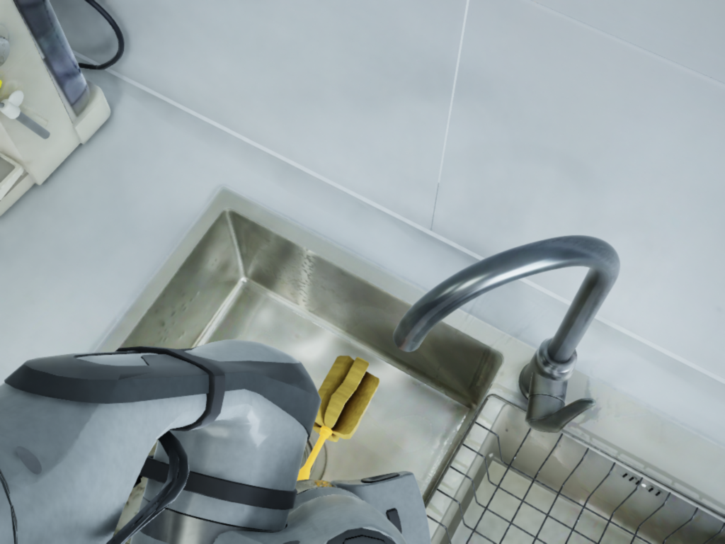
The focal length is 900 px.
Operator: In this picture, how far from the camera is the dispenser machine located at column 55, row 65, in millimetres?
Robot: 995
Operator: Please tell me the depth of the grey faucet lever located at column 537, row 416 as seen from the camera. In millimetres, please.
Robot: 889
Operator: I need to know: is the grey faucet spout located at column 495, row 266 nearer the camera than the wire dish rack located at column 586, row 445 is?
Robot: Yes.
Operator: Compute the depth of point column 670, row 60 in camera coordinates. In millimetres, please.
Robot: 658
